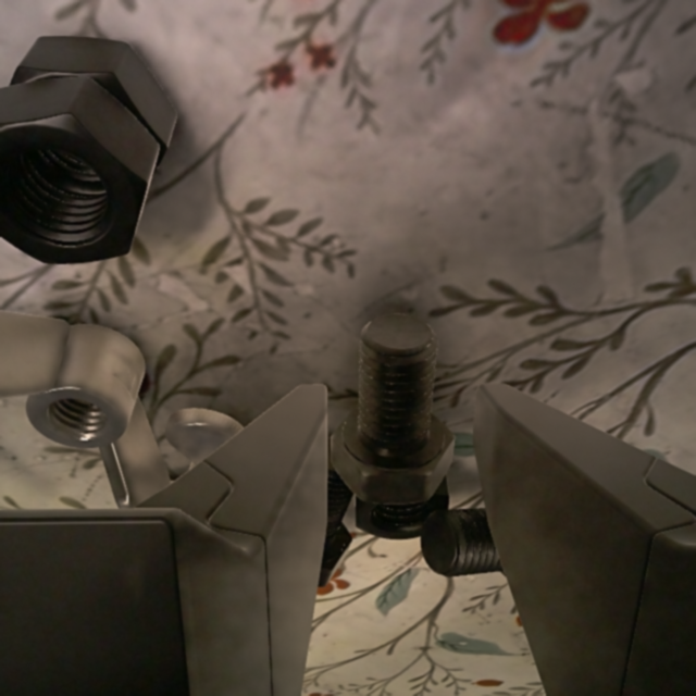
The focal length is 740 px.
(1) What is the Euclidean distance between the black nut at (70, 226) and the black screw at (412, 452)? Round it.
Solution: approximately 3 in
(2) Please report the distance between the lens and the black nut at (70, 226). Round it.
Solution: approximately 4 in
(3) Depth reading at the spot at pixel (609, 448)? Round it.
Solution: approximately 3 in
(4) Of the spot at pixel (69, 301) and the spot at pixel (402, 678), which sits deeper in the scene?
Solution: the spot at pixel (402, 678)
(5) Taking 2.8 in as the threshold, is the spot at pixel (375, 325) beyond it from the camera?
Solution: yes
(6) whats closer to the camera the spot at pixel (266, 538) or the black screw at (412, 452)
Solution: the spot at pixel (266, 538)
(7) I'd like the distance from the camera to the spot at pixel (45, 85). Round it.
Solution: approximately 4 in
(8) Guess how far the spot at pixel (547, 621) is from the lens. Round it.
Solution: approximately 3 in
